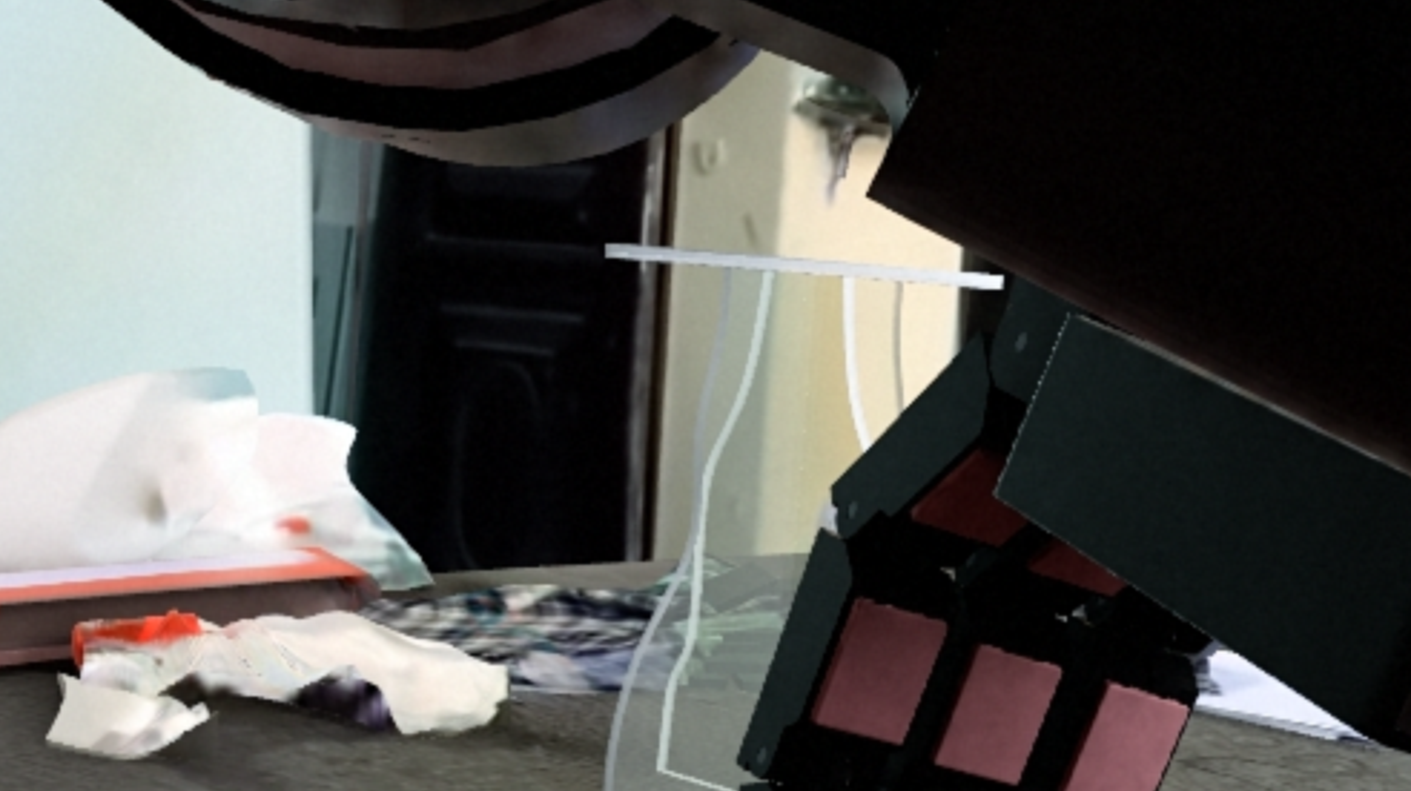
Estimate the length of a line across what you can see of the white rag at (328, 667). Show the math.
Actual size ≈ 16.3 cm
Edge pixels: (146, 639), (509, 695)
Size in pixels = √((509 − 146)² + (695 − 639)²) = 367 px
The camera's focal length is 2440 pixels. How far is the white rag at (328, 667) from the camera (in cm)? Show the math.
Depth = focal length × actual size ÷ size in pixels = 2440 × 16.3 ÷ 367 = 108.4 cm
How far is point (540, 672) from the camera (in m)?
1.153
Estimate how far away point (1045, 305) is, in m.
0.479
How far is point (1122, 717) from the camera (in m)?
0.556
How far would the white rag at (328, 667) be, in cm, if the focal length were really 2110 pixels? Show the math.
Depth = focal length × actual size ÷ size in pixels = 2110 × 16.3 ÷ 367 = 93.7 cm
